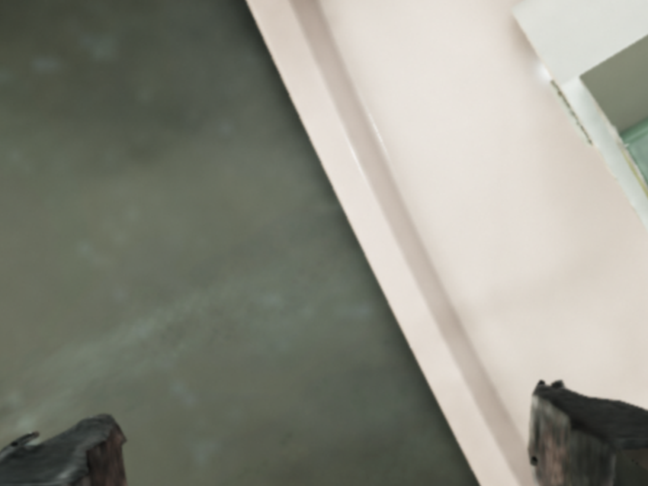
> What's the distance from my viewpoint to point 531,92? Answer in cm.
26.9 cm
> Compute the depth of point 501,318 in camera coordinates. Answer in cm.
29.2 cm
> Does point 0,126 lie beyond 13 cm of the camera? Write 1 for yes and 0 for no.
1
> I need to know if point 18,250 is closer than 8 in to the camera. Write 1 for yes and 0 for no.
0
